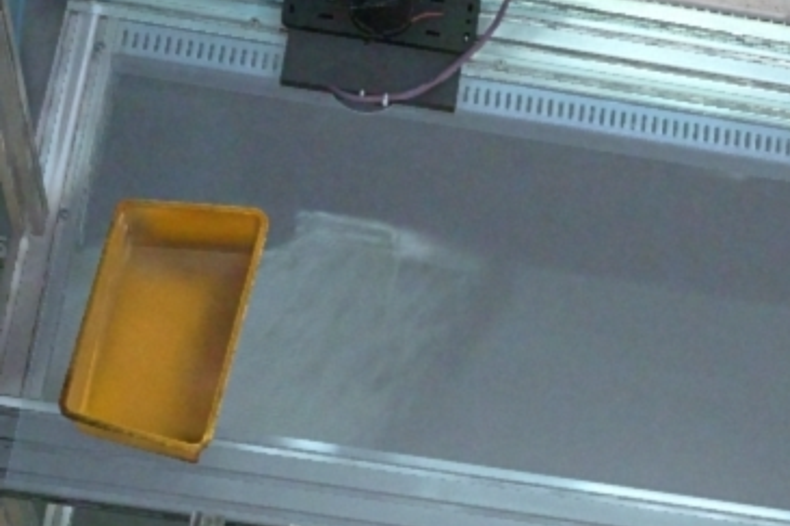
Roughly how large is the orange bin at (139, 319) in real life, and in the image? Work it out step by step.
Actual size ≈ 23.7 cm
Edges: (128, 445), (194, 203)
Apparent size = √((194 − 128)² + (445 − 203)²) = 251 px
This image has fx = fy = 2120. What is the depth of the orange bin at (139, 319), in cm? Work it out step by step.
Distance from the camera = focal length × actual size ÷ apparent size = 2120 × 23.7 ÷ 251 = 200.2 cm
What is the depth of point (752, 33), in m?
2.279
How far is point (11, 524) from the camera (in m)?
2.226
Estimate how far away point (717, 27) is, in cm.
227.6
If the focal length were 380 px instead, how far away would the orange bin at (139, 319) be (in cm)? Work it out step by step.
Distance from the camera = focal length × actual size ÷ apparent size = 380 × 23.7 ÷ 251 = 35.9 cm
